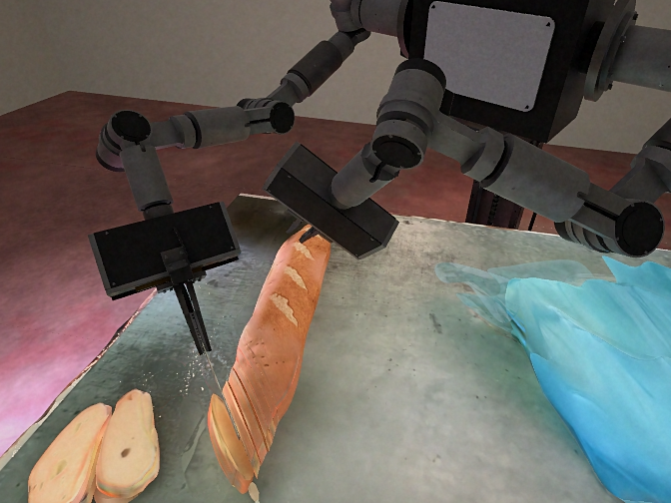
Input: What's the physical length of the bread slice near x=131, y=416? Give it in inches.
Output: 5.2 inches.
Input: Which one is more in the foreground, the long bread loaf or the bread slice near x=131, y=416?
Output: The bread slice.
